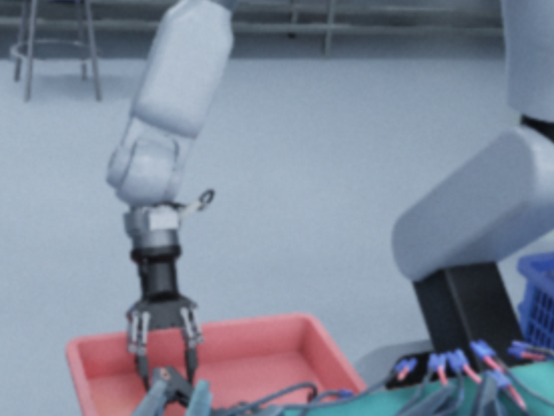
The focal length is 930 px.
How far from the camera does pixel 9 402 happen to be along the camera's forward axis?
2130 mm

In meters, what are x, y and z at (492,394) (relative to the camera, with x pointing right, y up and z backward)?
(0.207, -0.179, -0.880)

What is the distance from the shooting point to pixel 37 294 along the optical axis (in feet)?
8.447

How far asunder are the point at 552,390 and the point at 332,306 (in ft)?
5.452

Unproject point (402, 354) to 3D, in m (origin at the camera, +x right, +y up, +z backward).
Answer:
(0.256, -0.299, -1.885)

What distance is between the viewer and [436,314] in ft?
5.751

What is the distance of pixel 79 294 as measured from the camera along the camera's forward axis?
8.507 ft

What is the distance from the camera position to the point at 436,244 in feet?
5.567

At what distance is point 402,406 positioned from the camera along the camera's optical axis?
3.102ft

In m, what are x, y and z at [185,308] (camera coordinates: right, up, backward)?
(-0.121, -0.135, -1.270)

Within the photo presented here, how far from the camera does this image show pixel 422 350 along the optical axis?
190.5cm

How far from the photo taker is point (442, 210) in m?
1.669

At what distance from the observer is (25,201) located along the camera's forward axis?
310.8 cm
